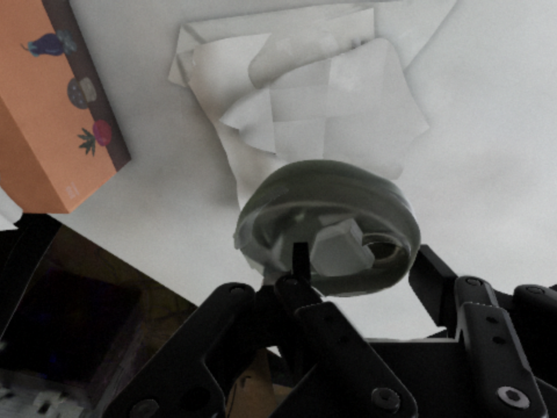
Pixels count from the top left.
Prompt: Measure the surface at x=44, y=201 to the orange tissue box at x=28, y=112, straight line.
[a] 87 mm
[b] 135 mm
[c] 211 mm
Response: a

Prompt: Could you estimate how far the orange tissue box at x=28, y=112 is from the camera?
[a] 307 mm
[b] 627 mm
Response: a

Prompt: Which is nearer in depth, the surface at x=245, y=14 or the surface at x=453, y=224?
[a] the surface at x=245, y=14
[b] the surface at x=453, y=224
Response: a

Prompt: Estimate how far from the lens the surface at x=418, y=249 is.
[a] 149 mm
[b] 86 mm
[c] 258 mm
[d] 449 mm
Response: a

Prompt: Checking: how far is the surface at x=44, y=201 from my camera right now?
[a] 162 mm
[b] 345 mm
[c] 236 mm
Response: b

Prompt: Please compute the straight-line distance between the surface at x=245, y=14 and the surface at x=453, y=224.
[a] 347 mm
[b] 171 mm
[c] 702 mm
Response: a

